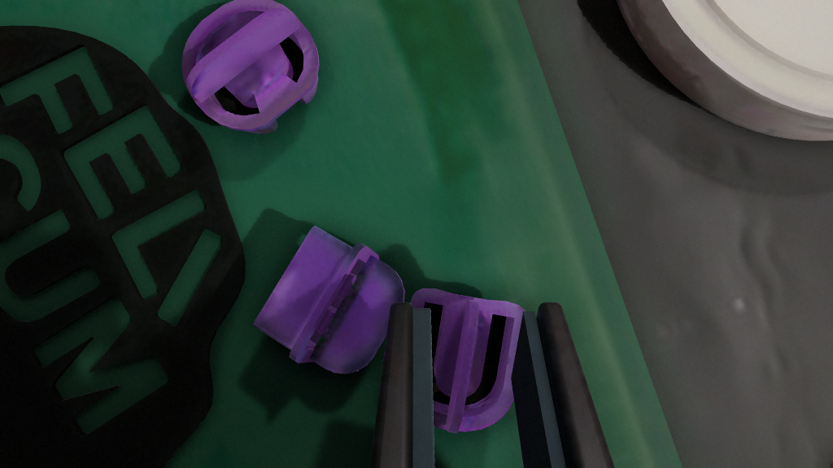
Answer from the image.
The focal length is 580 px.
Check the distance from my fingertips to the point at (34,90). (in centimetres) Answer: around 11.8 cm
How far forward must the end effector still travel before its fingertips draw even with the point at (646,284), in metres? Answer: around 0.028 m
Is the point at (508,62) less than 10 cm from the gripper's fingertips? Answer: yes
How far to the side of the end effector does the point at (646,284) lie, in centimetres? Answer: right: 4.4 cm
